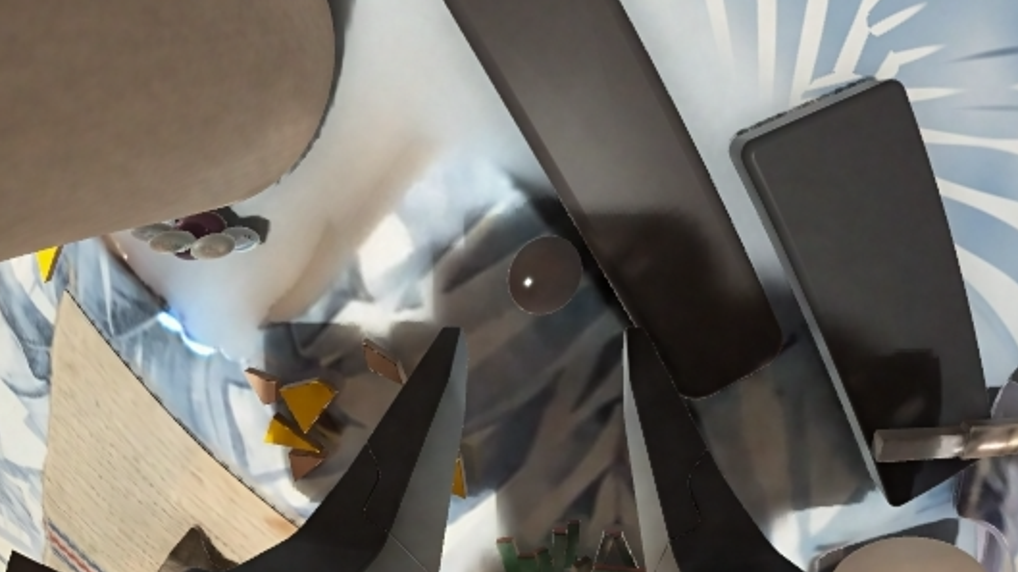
How wide is the brownish-grey disc, for grasping purposes? Use cm.
Answer:
1.9
Can you tell how far the black case at [670, 222] is from the camera? Use cm.
Answer:
14.5
